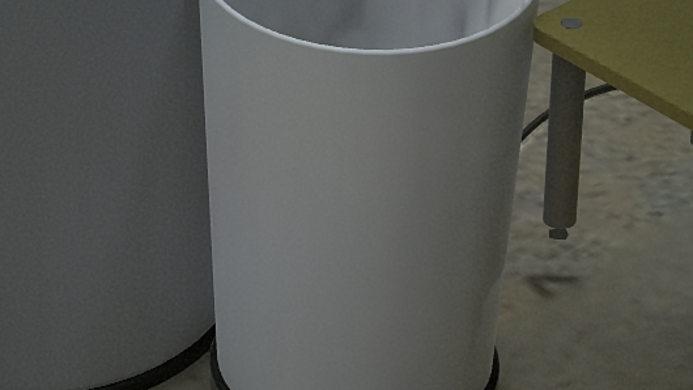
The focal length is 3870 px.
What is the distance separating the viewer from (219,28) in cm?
220.2

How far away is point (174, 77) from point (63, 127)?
7.5 centimetres

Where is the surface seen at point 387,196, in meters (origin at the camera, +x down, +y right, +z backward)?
(0.001, 0.024, -2.213)

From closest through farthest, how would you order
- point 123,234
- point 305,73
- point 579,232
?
point 305,73 < point 123,234 < point 579,232

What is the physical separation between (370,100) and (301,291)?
148 millimetres

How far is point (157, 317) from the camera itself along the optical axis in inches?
93.15

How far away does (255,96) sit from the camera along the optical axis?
86.56 inches

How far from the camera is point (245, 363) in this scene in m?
2.326

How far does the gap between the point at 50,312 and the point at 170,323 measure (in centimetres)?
8.8

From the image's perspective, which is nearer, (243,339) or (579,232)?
(243,339)

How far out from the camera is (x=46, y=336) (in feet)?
7.661

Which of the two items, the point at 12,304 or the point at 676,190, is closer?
the point at 12,304

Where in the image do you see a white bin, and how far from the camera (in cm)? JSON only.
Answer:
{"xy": [356, 55], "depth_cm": 215.3}

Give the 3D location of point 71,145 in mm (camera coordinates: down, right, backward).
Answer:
(-29, -161, -2264)

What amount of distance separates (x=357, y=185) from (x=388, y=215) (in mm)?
29

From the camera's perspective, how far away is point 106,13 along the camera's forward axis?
7.300ft

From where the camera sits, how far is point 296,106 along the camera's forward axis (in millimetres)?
2184

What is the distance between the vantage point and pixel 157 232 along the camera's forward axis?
2.332 metres
